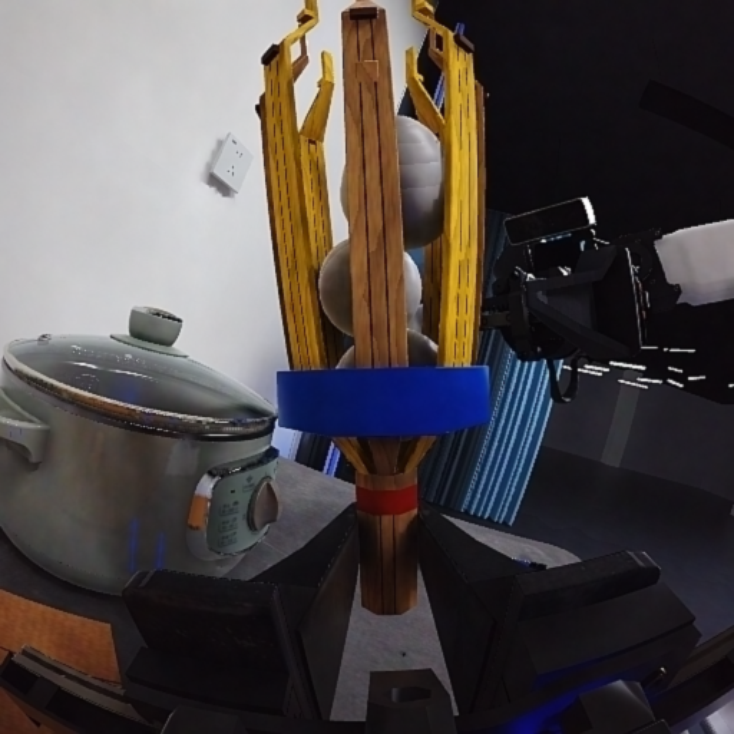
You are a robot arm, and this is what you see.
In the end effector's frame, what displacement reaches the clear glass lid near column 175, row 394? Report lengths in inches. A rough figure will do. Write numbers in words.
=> Five inches left, one inch up and three inches forward
